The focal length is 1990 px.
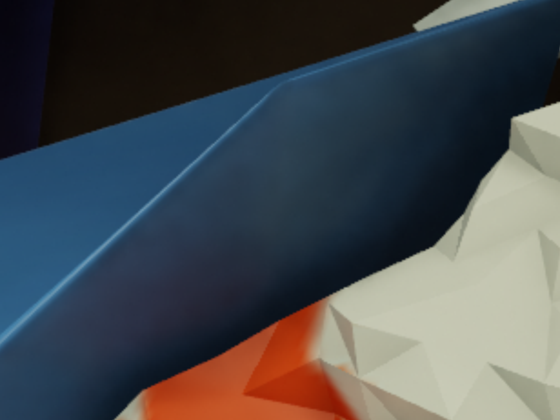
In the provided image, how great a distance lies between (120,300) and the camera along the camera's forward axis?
31.2 cm

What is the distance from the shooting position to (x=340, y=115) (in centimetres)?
32.4

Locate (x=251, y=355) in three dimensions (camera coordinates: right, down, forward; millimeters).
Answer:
(-5, 24, 329)

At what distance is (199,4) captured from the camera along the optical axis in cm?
53.5

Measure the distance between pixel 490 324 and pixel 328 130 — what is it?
41mm

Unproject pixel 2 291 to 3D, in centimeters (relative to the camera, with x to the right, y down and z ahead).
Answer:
(-4.7, 1.4, 33.6)

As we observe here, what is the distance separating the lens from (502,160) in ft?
1.15

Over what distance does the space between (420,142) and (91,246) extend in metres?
0.06

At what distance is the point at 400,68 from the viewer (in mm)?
331

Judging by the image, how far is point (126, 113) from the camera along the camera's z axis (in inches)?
21.58

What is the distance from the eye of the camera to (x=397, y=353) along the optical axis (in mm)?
320

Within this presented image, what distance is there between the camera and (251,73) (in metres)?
0.56

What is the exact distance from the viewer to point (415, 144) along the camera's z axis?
349 millimetres

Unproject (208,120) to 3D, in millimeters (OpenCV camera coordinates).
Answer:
(-13, -16, 360)

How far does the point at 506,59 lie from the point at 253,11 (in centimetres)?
19.1
